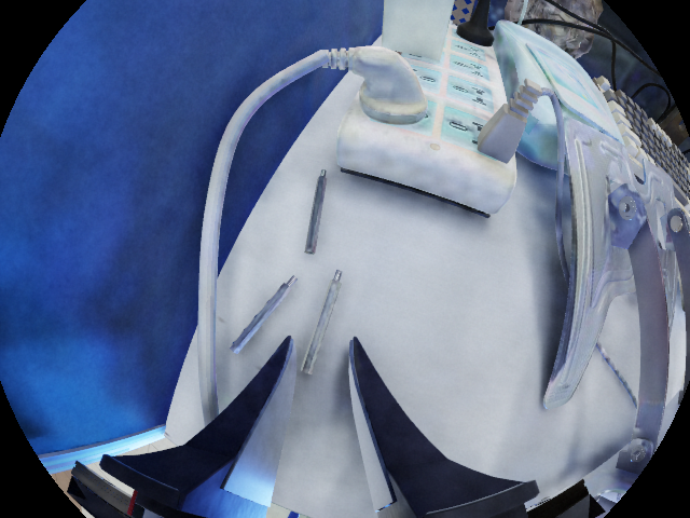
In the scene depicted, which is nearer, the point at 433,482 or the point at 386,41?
the point at 433,482

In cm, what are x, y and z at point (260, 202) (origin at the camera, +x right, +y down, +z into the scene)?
(-4.8, -3.2, 13.6)

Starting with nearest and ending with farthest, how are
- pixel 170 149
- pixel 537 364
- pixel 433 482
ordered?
pixel 433 482
pixel 170 149
pixel 537 364

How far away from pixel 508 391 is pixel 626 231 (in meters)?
0.108

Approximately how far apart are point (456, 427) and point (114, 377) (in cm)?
15.3

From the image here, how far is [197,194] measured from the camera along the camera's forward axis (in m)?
0.090

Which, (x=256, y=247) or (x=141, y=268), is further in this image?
(x=256, y=247)

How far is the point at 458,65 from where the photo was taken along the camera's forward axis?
132mm

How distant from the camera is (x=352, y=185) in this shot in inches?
5.39

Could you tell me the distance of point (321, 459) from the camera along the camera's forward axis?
0.304ft

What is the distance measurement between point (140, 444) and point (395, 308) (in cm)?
15.4

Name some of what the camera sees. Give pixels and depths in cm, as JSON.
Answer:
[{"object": "reading stand", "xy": [628, 239], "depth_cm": 7.1}, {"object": "socket strip", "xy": [467, 144], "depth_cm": 10.5}, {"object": "steel spacer", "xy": [316, 346], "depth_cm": 10.5}]

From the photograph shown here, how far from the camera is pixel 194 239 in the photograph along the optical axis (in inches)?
3.82

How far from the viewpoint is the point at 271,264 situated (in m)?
0.124

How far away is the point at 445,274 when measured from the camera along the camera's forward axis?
0.119 m

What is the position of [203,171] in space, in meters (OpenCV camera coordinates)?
(-0.058, -0.036, 0.087)

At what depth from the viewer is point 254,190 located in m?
0.131

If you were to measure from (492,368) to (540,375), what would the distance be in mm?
36
